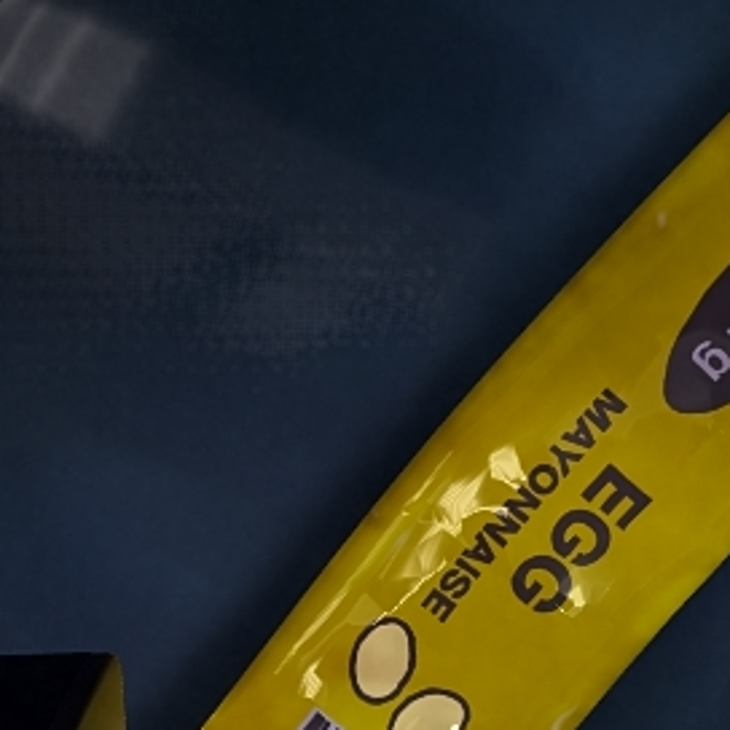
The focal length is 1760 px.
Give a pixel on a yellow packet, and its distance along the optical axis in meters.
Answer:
(666, 438), 0.160 meters

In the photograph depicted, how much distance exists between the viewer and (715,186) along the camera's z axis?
0.159m

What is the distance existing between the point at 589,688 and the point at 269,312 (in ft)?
0.153

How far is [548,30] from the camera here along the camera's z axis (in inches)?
6.55

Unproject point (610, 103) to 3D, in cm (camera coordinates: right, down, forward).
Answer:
(2.3, -2.5, 16.7)

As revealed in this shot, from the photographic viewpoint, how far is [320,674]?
16.6 cm

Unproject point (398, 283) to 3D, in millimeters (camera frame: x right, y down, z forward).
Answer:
(3, -8, 171)

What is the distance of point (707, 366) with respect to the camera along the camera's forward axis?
0.521 feet

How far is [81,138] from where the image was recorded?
0.172 meters

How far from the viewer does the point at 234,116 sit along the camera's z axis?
17.0cm

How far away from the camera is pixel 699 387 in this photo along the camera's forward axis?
159mm

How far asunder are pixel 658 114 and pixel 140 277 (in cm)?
5.2

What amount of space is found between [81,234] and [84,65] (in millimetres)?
16

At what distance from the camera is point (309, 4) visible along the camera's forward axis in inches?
6.62
